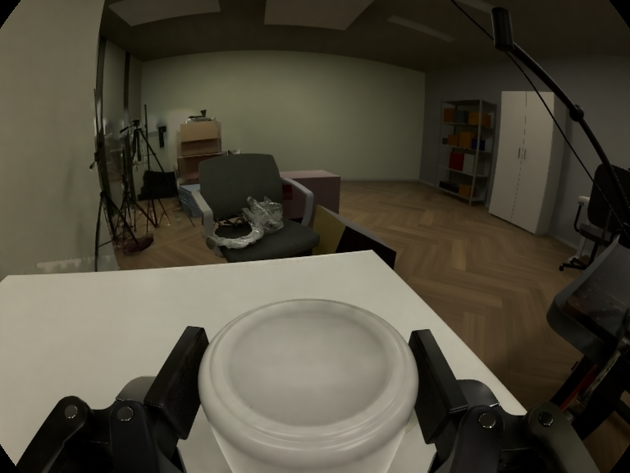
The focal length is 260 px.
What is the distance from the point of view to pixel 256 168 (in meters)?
1.43

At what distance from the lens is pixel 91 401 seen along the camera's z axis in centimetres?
13.7

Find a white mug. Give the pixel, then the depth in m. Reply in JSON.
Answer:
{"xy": [259, 407], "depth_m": 0.055}

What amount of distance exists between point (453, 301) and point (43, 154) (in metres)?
2.50

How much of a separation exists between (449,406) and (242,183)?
144.6 cm

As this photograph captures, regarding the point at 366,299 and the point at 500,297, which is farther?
the point at 500,297

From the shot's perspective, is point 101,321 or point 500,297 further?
point 500,297

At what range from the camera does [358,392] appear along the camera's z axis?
0.06m

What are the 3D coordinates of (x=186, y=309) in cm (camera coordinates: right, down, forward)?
(-15.7, 8.9, 28.3)

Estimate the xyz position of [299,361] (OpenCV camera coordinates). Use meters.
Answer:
(-0.005, 0.037, 0.071)

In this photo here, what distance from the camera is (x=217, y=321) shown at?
268 mm

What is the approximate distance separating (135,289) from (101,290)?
6.6 cm

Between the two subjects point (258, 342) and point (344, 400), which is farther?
point (258, 342)

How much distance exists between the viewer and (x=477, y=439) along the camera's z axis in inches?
1.48

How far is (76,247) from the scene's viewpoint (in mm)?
1086

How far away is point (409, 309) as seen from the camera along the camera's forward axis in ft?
0.96

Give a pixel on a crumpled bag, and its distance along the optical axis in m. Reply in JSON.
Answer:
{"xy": [266, 208], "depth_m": 1.277}

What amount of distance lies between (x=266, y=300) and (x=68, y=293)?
332 millimetres

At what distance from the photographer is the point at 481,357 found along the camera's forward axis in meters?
1.01
